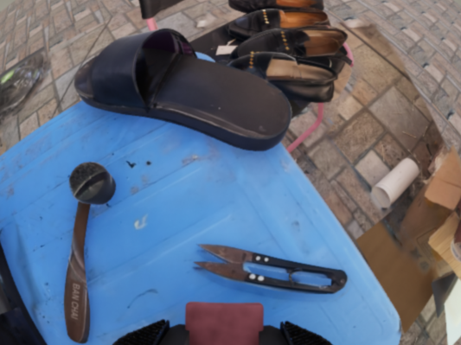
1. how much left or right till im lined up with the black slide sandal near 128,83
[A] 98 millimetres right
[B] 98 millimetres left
B
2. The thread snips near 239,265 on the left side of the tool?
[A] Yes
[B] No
B
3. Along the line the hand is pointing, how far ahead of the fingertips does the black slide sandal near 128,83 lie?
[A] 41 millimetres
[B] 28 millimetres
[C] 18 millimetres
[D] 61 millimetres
D
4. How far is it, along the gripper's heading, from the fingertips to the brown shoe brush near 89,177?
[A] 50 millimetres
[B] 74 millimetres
A
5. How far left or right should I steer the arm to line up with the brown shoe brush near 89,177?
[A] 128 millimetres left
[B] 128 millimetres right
A
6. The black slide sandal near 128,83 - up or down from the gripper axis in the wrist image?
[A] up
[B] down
A
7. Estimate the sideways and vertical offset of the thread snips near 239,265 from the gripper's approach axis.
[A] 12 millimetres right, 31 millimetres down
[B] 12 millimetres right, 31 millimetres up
B
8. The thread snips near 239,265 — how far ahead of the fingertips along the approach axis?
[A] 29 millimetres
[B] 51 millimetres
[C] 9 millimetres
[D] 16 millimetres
B
